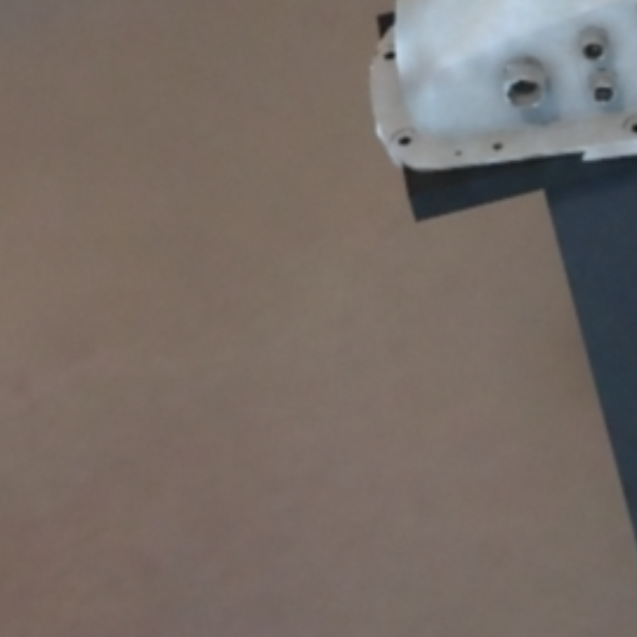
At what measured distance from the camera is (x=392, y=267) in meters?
2.16

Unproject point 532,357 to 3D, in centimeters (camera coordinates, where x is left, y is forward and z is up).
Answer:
(-22.0, 201.2, -4.0)

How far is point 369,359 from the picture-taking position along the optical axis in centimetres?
207.3

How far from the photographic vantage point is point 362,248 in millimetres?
2194

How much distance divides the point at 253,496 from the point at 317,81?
2.124 feet

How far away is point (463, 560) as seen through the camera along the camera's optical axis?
1860 millimetres

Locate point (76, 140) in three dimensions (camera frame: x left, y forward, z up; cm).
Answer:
(30.2, 247.3, 22.4)

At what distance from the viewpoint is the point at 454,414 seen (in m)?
1.99

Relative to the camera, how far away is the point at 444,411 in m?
1.99

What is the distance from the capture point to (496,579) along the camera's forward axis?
183.5 cm

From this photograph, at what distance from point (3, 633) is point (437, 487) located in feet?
1.46

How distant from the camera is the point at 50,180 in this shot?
243.0 cm

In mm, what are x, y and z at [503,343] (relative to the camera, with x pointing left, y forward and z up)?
(-193, 2036, -26)

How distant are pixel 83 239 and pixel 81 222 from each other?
0.03 metres

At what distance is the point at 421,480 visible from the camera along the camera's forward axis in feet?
6.37
